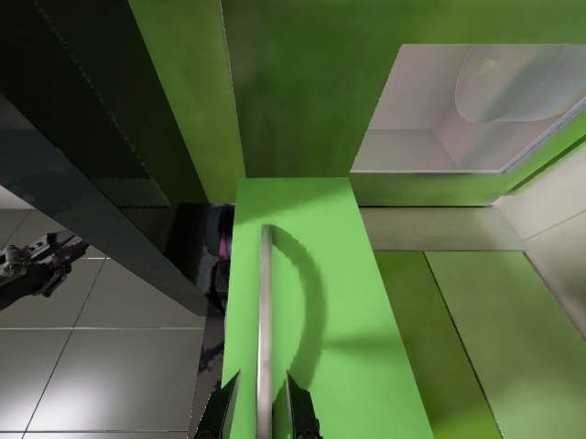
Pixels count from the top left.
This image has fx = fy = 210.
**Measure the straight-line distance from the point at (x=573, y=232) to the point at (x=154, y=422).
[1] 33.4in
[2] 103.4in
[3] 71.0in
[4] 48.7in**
4

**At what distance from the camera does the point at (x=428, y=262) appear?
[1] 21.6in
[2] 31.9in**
1

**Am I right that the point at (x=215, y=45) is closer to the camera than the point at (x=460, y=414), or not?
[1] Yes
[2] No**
1

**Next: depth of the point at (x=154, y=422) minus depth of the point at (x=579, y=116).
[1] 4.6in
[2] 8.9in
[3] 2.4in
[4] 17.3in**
2

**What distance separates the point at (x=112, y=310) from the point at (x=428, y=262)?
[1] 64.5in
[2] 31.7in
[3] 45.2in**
3

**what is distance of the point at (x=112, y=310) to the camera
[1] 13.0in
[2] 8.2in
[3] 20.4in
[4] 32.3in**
4

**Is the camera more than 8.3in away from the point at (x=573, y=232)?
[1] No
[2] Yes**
2

